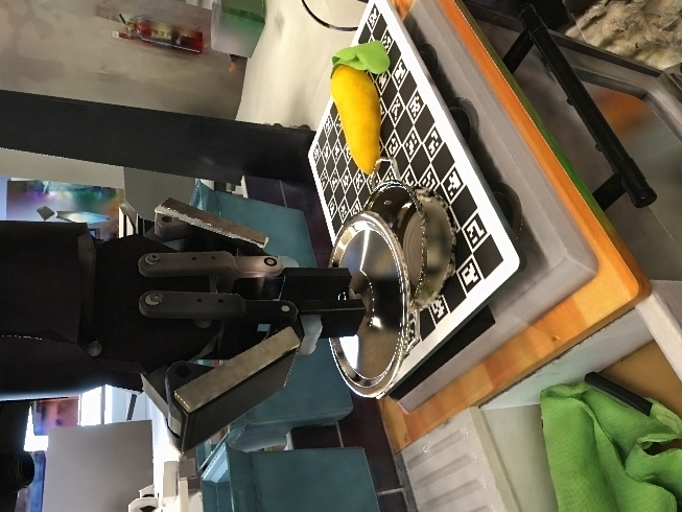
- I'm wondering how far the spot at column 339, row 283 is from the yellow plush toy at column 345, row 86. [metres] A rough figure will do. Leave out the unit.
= 0.22
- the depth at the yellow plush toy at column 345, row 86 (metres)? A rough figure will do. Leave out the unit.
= 0.41
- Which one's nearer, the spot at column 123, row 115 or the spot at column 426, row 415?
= spot at column 426, row 415
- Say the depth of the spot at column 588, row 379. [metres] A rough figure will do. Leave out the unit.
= 0.37
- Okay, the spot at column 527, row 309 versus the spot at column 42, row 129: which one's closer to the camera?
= spot at column 527, row 309
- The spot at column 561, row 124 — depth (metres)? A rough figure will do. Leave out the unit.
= 0.43
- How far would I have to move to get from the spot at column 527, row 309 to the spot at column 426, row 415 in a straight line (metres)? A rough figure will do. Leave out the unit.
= 0.15
